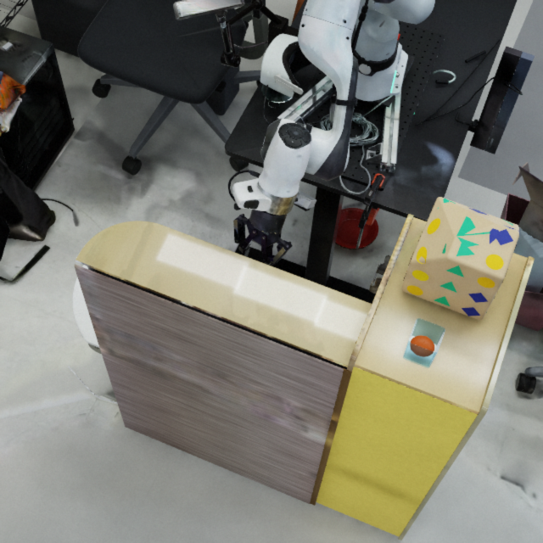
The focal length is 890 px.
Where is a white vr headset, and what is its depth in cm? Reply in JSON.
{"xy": [280, 58], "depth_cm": 236.9}
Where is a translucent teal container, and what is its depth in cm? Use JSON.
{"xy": [421, 326], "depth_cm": 176.4}
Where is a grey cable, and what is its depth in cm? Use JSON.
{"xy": [366, 142], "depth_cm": 240.0}
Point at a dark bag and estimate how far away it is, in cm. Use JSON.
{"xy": [22, 223], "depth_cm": 296.6}
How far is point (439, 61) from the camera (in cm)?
259.6
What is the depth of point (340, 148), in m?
1.852
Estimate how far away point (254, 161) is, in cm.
239.7
